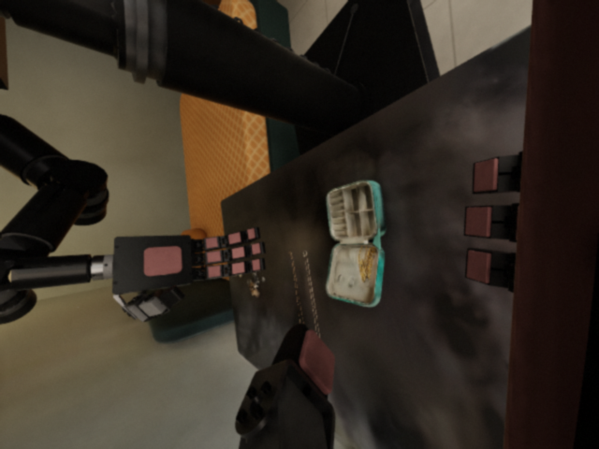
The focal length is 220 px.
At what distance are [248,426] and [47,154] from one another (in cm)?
79.0

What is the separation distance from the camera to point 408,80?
1.987 ft

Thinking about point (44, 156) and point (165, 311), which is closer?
point (165, 311)

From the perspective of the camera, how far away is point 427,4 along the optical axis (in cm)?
90.4

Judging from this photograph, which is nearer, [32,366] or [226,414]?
[226,414]

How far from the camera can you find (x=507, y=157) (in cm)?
15.8

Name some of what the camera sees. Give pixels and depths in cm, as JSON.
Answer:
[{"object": "gold necklace", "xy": [372, 249], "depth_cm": 33.7}, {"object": "green jewelry case", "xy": [352, 227], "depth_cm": 37.6}]

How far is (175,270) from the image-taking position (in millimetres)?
445

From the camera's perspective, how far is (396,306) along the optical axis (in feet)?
1.12

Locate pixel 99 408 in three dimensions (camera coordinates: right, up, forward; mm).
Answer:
(-611, -562, 658)

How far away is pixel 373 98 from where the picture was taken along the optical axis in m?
0.69

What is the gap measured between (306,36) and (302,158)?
147.3 centimetres

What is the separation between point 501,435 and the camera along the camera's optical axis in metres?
0.26

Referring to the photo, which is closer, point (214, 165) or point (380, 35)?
point (380, 35)

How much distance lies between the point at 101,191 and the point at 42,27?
0.33 m

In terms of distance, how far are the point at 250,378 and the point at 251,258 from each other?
40.8 centimetres

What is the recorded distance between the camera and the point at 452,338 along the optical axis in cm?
28.6

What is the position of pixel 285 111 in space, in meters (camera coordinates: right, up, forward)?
(-0.036, 0.303, 0.578)
